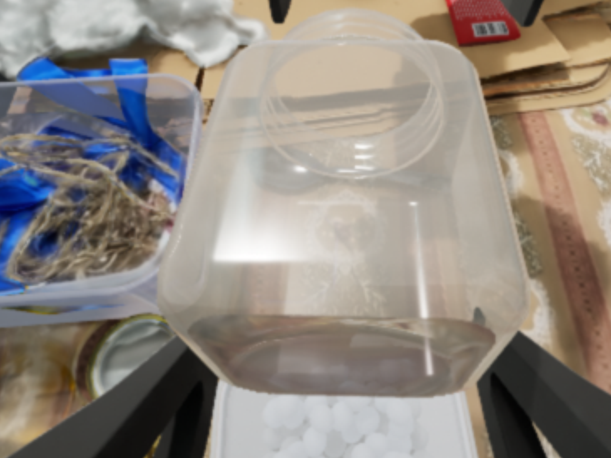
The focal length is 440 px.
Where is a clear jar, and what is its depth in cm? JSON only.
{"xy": [303, 203], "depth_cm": 7.0}
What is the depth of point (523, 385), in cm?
7.9
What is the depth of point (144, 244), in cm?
29.4
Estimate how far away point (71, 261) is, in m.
0.259
